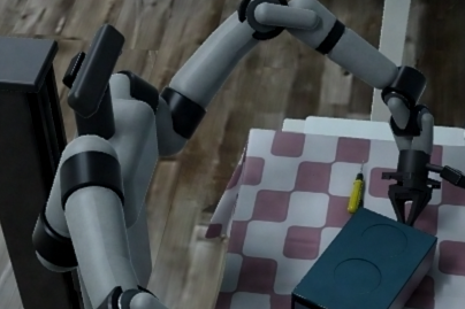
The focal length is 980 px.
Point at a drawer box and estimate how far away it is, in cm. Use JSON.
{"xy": [382, 257], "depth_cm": 166.9}
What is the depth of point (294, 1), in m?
1.683
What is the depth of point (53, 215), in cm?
143.6
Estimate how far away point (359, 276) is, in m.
1.649
